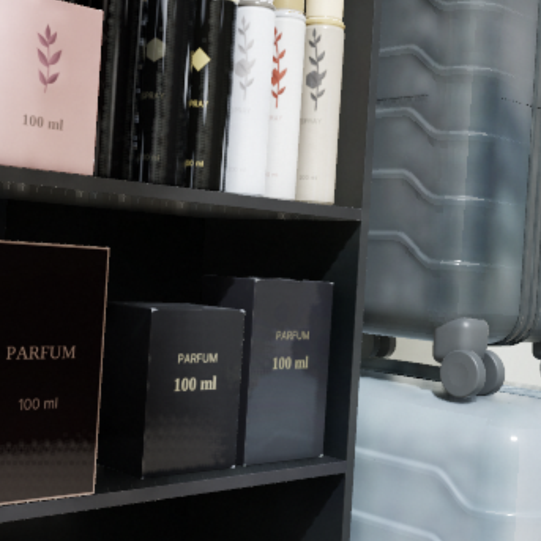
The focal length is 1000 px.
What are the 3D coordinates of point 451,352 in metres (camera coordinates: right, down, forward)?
(0.183, 0.083, 1.009)

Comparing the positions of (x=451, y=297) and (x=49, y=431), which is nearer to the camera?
(x=49, y=431)

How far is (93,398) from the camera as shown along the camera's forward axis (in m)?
0.805

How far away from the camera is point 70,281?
786mm

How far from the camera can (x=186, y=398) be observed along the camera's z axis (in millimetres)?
904

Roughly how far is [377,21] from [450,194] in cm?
19.2

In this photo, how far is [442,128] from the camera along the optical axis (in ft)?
3.349

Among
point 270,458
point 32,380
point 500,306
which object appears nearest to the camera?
point 32,380

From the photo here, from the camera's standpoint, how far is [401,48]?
1060mm

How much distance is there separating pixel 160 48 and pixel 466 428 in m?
0.462

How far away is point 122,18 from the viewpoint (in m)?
0.830

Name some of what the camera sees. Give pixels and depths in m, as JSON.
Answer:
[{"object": "dark brown box", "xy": [40, 349], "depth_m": 0.771}]

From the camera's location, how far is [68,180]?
2.560 ft

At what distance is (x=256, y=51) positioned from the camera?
93.0cm

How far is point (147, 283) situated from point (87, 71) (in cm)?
39.4

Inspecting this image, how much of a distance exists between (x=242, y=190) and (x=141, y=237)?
241 mm

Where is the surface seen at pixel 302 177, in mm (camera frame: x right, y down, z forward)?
(31, -92, 988)
